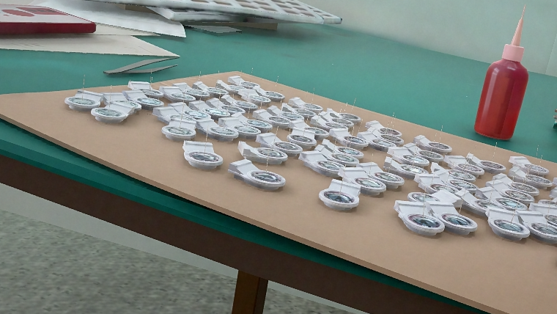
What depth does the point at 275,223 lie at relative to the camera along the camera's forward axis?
273 mm

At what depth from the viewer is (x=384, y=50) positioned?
1137mm

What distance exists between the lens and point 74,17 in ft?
2.217

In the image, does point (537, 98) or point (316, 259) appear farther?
point (537, 98)

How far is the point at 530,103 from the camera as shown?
827 mm

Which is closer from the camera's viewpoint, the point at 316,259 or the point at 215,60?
the point at 316,259

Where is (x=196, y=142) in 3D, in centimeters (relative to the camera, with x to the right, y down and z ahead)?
(-4.7, -0.8, 34.7)

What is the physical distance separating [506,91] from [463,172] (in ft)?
0.612

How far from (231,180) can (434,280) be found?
12.2 cm

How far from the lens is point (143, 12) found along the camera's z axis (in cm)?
91.8

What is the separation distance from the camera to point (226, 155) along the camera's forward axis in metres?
0.359

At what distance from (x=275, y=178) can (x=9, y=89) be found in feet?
0.712

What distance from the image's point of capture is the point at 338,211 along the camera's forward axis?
0.988 ft

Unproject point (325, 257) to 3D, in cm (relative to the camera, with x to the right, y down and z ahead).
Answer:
(2.1, 4.5, 26.9)

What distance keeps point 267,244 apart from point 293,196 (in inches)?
1.57

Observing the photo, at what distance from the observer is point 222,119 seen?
414mm

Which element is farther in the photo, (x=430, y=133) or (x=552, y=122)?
(x=552, y=122)
